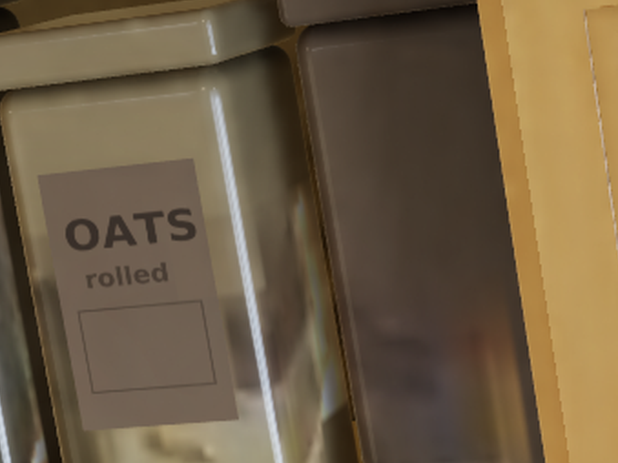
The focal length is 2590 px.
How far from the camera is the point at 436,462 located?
1.006 m

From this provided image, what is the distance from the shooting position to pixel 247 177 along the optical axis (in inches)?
39.56

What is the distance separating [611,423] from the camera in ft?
2.884

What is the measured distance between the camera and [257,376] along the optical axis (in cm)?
100.9

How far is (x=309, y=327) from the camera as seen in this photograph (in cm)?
104.8

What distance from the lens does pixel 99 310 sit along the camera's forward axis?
3.366 ft

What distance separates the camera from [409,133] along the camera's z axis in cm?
98.4

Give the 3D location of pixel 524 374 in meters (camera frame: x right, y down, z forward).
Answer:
(0.082, 0.055, 0.986)

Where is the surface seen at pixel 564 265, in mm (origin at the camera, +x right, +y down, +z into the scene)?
(86, 11, 874)

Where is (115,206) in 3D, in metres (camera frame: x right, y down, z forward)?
(-0.075, -0.010, 1.015)

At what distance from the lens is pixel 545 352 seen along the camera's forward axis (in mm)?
885

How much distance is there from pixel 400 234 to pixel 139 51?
0.401ft

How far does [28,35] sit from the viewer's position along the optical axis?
1014 mm
